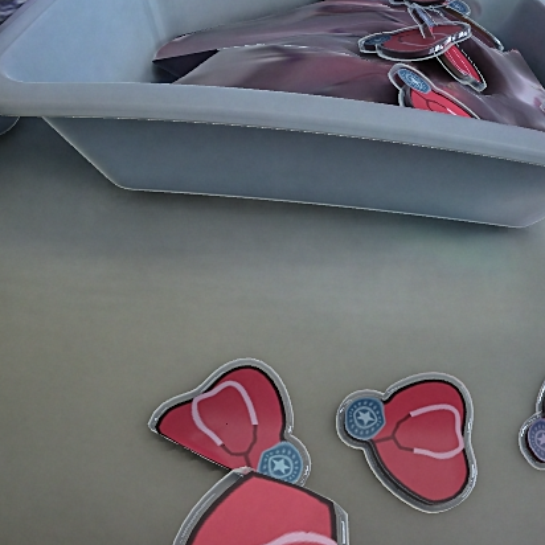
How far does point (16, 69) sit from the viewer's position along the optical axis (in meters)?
0.18

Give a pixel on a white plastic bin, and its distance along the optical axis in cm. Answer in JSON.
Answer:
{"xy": [368, 158], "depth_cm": 20.1}

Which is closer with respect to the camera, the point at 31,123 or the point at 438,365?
the point at 438,365

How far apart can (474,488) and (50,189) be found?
24.8cm

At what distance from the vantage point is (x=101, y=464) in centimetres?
16.5

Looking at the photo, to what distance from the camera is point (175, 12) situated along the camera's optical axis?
331mm

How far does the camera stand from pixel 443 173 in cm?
20.7

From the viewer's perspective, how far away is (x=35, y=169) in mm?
262

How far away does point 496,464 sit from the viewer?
174 millimetres

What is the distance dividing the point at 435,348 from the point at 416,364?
0.01 meters

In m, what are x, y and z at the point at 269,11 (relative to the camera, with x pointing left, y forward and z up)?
(-0.001, 0.330, 0.188)

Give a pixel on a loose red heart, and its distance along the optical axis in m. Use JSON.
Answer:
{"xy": [269, 543], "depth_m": 0.105}

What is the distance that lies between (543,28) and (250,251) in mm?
252

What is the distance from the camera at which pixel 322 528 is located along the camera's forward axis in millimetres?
108

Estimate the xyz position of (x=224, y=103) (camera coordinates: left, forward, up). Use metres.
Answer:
(0.015, 0.157, 0.055)

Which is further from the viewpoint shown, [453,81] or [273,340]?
[453,81]

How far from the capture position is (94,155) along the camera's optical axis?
21.3 cm

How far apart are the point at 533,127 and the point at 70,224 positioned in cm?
24.1

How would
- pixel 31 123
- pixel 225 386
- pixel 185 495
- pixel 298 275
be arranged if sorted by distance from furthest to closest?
pixel 31 123, pixel 298 275, pixel 225 386, pixel 185 495
